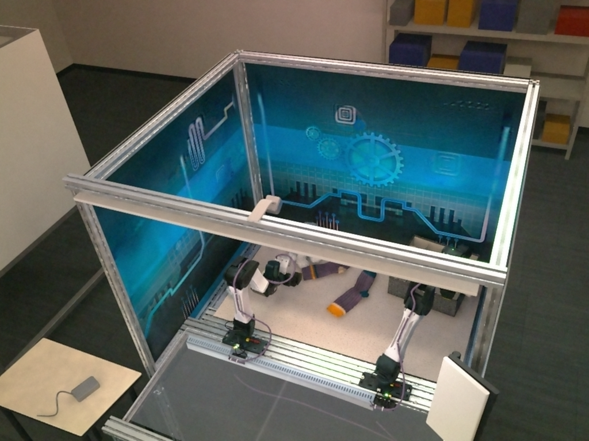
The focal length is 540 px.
### depth from camera for the purple sock near (354, 294)
[meters] Round it.
2.5

### Answer this for the image: the surface at (451, 259) closer to the camera than the surface at (163, 192)? Write 1 for yes and 0 for no.
1

### Find the real distance, not the image one, between the surface at (236, 250) and the purple sock near (354, 294). [meters] Round it.
0.7

